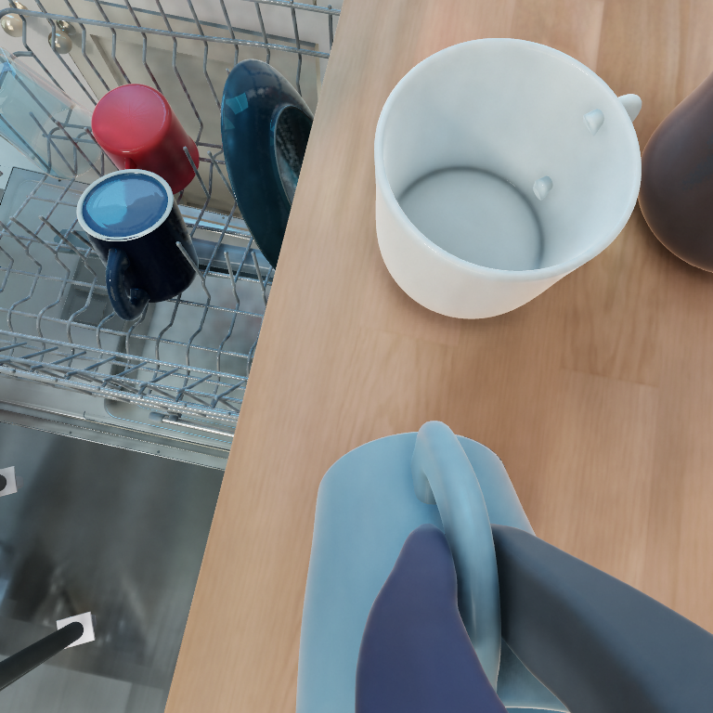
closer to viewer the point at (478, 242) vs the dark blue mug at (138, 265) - the point at (478, 242)
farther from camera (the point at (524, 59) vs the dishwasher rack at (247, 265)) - the dishwasher rack at (247, 265)
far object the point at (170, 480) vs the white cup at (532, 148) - the point at (170, 480)
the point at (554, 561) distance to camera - 0.112 m
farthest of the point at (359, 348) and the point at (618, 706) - the point at (359, 348)
